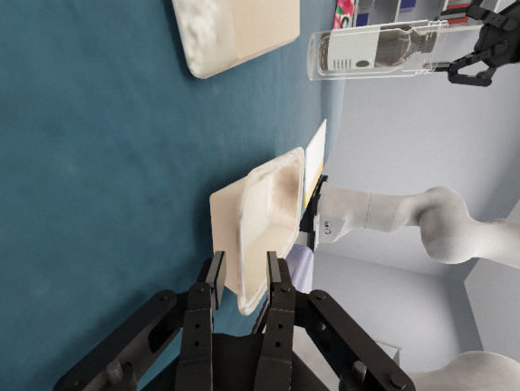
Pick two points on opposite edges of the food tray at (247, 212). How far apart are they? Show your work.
Real size ≈ 12.2 cm
Opposite edges: (246, 314), (258, 167)
Size in pixels = √((258 − 246)² + (314 − 167)²) = 147 px
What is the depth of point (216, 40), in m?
0.129
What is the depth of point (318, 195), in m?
0.703
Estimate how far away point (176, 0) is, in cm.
12.2
